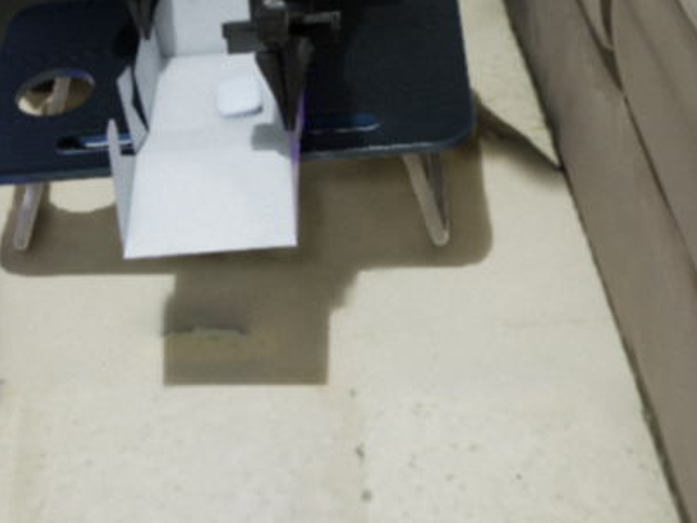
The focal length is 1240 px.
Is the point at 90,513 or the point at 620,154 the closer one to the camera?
the point at 90,513

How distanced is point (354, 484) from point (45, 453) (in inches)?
12.21

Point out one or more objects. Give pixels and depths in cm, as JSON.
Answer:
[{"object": "small white case", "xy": [244, 102], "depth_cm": 127.8}]

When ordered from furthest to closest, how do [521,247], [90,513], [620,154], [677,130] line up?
[521,247] > [620,154] > [90,513] > [677,130]

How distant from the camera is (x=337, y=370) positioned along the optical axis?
4.276ft

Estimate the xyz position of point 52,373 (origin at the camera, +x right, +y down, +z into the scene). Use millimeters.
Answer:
(-314, 119, 1298)

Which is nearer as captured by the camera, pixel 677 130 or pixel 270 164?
pixel 677 130

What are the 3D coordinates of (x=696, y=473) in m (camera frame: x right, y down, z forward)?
(0.298, 0.182, 1.080)

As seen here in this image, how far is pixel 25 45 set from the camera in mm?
1430

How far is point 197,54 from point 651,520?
0.685 meters

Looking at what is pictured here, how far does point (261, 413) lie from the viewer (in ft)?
4.132

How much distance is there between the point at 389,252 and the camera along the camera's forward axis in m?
1.437

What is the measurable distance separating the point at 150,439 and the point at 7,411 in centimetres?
15.7

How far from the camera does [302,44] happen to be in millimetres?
1081

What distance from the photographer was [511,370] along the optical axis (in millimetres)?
1304

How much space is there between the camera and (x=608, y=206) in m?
1.304

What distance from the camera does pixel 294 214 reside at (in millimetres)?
1112

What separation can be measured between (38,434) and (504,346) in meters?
0.496
